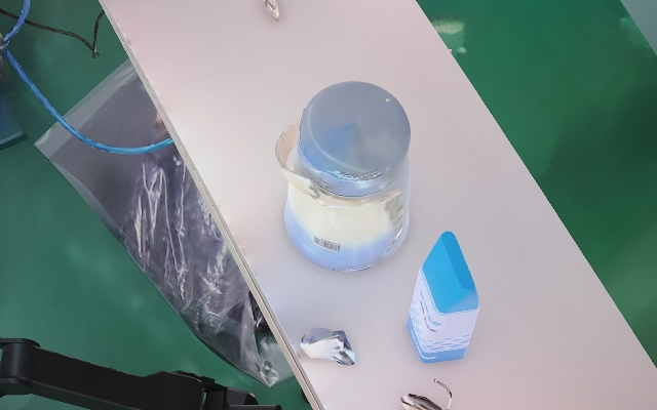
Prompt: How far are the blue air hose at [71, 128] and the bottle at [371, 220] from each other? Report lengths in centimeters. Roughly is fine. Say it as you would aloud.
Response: sixty-five centimetres

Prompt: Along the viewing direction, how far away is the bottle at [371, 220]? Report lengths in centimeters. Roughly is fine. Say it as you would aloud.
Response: one hundred twenty-eight centimetres

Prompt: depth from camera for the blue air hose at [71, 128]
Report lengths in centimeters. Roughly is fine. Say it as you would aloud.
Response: one hundred seventy-nine centimetres

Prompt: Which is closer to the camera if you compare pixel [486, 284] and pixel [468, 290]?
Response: pixel [468, 290]

